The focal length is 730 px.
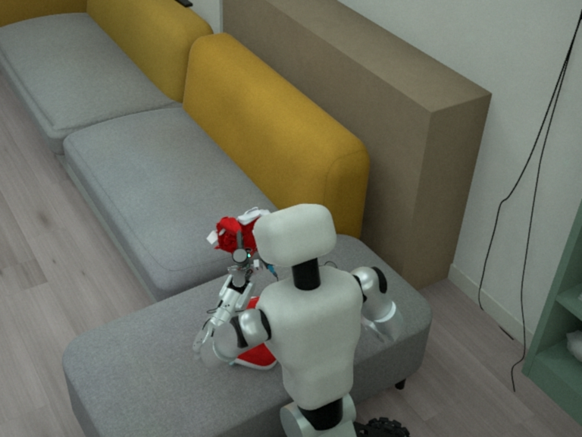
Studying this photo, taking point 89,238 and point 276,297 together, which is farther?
point 89,238

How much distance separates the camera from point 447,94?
2547mm

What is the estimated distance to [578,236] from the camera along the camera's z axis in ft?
7.464

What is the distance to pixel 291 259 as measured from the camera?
5.631 ft

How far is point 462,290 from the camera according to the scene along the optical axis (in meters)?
3.030

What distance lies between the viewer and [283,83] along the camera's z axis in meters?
2.995

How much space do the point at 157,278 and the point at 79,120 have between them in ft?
3.693

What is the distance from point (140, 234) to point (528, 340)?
1511 millimetres

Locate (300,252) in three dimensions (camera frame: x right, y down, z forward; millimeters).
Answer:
(22, 79, 1720)

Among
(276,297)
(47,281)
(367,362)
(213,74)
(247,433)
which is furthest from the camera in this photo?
(213,74)

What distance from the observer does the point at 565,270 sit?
92.90 inches

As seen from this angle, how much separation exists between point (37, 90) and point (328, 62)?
1520 mm

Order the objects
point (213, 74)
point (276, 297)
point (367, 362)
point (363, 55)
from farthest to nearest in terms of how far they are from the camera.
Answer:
point (213, 74), point (363, 55), point (367, 362), point (276, 297)

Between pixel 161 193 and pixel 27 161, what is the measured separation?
1144 mm

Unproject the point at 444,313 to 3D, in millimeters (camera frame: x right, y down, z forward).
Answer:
(612, 379, 2924)

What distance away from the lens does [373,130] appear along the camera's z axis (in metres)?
2.764

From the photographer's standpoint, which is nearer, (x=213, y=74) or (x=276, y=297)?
(x=276, y=297)

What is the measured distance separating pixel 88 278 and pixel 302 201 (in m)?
0.965

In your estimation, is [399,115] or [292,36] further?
[292,36]

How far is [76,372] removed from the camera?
218.4 centimetres

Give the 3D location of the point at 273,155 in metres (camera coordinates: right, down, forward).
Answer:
(-0.066, -0.245, 2.837)

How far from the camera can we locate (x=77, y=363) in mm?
2207

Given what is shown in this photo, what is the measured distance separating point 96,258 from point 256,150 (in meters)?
0.829
